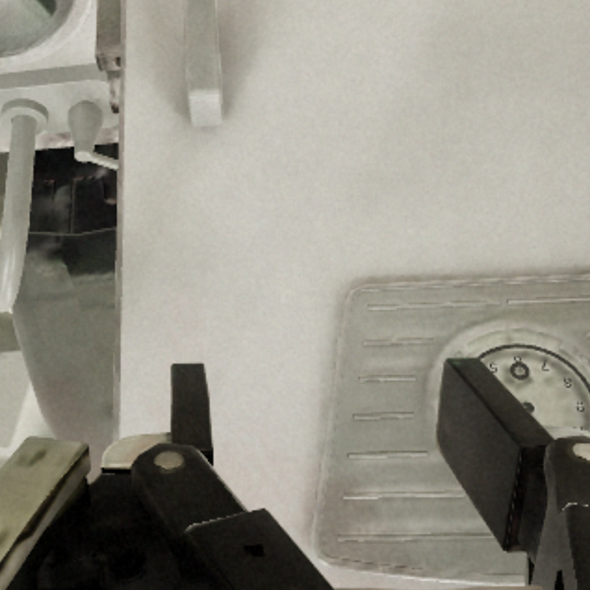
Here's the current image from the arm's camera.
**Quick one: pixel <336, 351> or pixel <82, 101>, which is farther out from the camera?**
pixel <82, 101>

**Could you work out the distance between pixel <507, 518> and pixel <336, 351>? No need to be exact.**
~12 centimeters

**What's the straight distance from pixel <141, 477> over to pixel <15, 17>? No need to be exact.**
~53 centimeters

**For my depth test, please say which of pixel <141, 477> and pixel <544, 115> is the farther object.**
pixel <544, 115>

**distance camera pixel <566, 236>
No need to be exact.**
~28 centimeters

